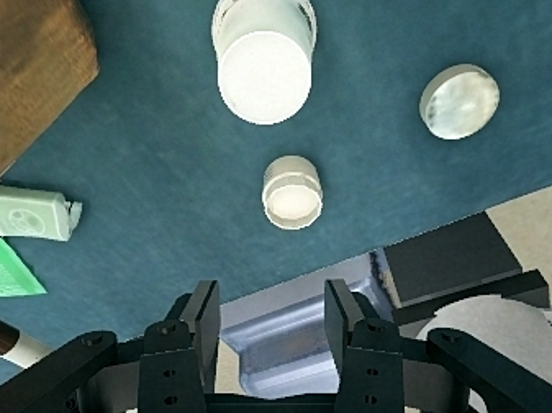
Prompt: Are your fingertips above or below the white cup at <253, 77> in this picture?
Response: below

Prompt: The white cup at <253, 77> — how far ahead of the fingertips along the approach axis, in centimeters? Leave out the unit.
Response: 9.9

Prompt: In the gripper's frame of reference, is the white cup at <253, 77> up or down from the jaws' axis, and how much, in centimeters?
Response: up 9.5

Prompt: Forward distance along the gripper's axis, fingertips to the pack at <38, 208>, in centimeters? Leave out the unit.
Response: 21.3

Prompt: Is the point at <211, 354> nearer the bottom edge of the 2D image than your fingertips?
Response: yes

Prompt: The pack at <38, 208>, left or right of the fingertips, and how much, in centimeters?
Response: left 21.1

